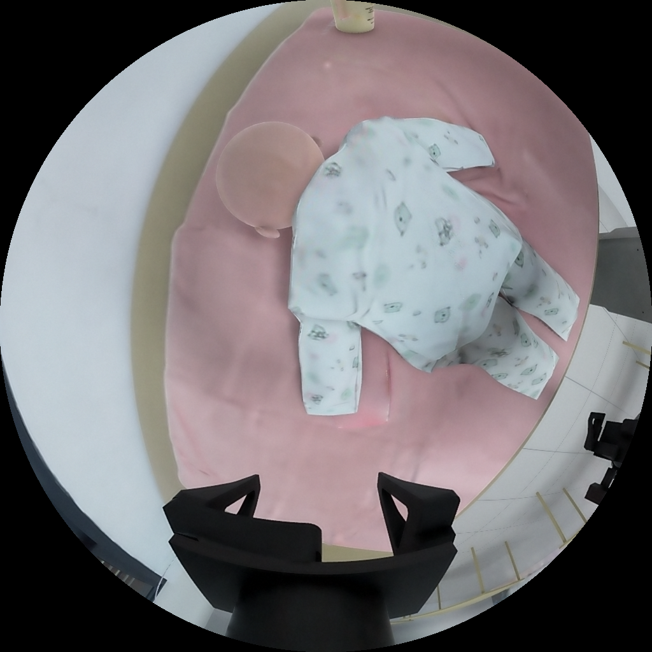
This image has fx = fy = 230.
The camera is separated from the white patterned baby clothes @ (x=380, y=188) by 5.7in.
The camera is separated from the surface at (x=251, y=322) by 11.1in.
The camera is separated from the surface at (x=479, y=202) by 6.7in.
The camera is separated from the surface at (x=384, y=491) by 4.9in.
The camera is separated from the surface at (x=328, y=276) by 7.3in.
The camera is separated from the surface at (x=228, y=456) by 13.6in.
